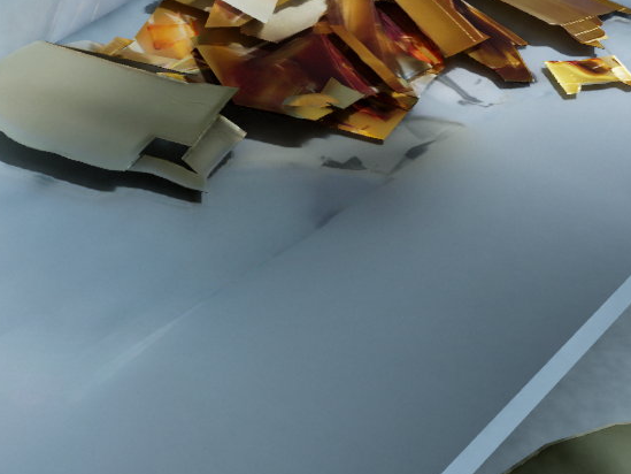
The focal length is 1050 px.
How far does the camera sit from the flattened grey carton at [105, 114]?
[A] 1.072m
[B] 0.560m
[B] 0.560m

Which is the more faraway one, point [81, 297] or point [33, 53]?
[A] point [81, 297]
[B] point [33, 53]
[B] point [33, 53]

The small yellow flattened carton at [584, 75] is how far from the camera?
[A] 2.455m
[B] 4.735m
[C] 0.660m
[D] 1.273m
[C] 0.660m

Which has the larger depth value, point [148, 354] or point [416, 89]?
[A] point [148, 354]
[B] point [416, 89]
[B] point [416, 89]

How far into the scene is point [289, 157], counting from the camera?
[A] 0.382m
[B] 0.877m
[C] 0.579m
[C] 0.579m

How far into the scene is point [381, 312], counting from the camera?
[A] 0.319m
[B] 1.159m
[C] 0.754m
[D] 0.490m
[D] 0.490m

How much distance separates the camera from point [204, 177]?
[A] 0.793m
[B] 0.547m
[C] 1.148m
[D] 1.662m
[B] 0.547m

